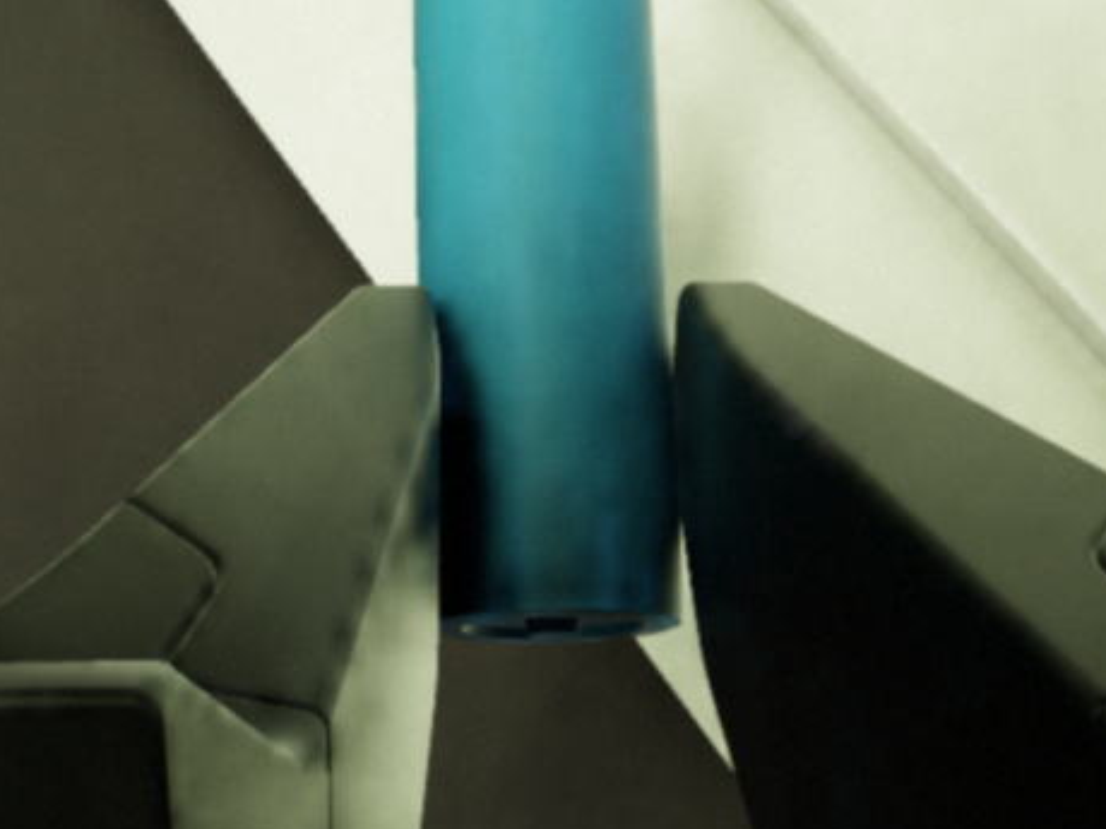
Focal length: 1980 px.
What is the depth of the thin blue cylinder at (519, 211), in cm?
11.2
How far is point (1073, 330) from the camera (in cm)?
17.9
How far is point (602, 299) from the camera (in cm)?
10.8
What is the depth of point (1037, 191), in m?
0.177
